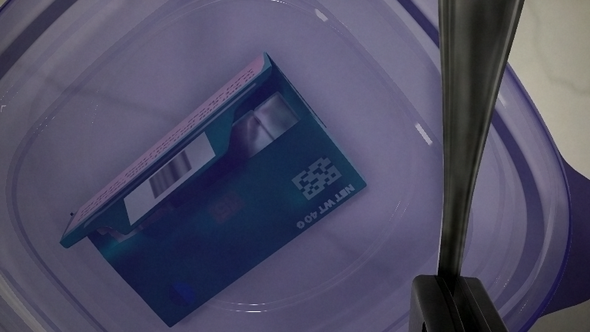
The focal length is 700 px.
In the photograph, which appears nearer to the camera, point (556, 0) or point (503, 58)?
point (503, 58)

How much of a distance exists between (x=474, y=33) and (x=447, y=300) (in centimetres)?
5.6

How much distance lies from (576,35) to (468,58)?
11.1cm

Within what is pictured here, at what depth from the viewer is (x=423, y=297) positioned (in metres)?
0.15

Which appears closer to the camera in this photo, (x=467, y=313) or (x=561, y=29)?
(x=467, y=313)

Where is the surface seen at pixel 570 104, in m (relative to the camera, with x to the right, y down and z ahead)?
(0.097, -0.021, 0.244)

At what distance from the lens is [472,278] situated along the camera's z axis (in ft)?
0.52

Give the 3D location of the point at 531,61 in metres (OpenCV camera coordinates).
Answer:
(0.081, -0.036, 0.240)

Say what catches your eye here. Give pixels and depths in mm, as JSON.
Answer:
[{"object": "clear container", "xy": [12, 300], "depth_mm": 215}]

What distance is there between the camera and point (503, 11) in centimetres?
14.5

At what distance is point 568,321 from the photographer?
268mm

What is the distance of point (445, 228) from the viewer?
157mm

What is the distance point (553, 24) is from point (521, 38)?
0.01 meters

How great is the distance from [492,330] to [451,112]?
0.05 metres

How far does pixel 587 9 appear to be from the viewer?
0.23 m

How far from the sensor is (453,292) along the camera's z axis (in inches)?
6.31

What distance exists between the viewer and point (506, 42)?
0.15 meters
